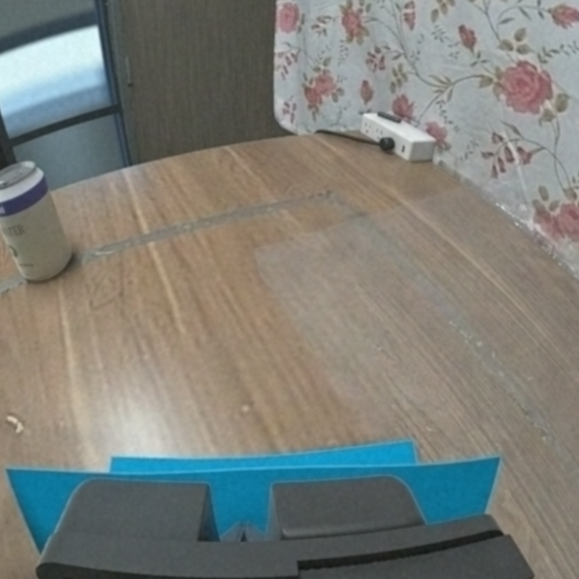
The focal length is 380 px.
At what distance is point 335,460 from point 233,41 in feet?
5.877

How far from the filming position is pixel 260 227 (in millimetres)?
440

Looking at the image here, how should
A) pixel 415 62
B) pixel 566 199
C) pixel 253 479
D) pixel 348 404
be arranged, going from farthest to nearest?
1. pixel 415 62
2. pixel 566 199
3. pixel 348 404
4. pixel 253 479

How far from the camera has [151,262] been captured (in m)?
0.385

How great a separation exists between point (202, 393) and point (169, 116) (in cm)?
165.3

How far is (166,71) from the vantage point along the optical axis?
4.719ft

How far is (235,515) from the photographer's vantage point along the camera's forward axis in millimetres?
136

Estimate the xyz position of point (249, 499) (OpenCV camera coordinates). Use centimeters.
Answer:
(-1.5, 8.4, 13.7)

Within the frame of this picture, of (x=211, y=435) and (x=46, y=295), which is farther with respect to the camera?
(x=46, y=295)

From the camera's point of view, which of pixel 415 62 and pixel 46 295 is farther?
pixel 415 62

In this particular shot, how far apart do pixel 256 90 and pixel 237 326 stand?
1.714 m

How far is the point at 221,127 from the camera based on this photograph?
5.756 ft

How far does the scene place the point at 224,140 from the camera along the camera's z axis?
1808 mm

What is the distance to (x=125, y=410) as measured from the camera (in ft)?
0.850

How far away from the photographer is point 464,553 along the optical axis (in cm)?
3.5

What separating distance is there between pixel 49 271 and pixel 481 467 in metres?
0.413

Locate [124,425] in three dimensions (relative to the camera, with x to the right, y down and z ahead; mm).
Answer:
(-122, 99, 250)

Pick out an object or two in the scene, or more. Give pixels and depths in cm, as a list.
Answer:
- white power strip [415, 144]: 60.5 cm
